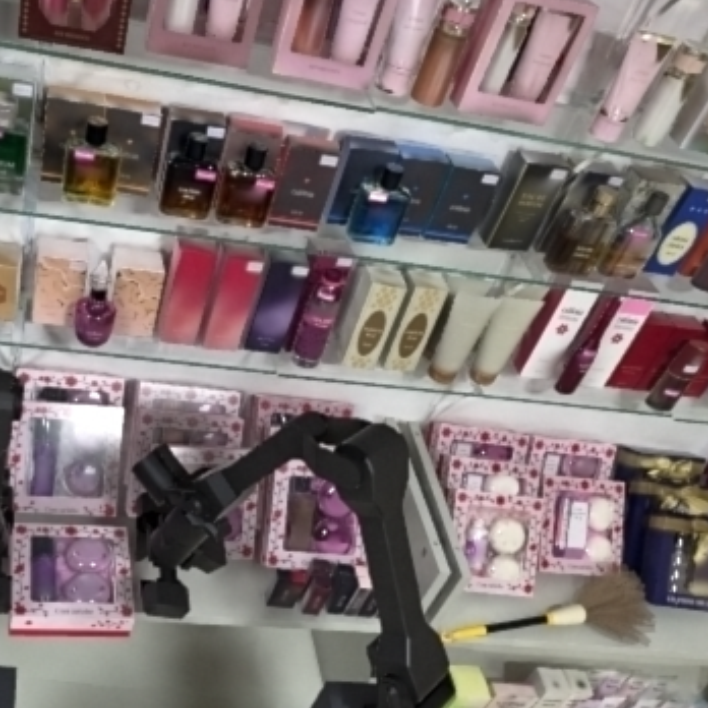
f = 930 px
Relative to the camera, the point at 450,33 sits at a depth of 1.15m.
Going straight from the point at 450,33 to the floral gift box seen at 84,580 covers 0.83m.
From the viewpoint of this photo, the floral gift box seen at 84,580 is 1.23m away.
distance from the point at 361,582 to the point at 643,676 is roughly 0.77m
Given the point at 643,676 and the point at 361,582, the farther one from the lens is the point at 643,676.
From the lens, the point at 141,116 is about 1.17m away.
The point at 521,155 is at a depth of 1.35m.
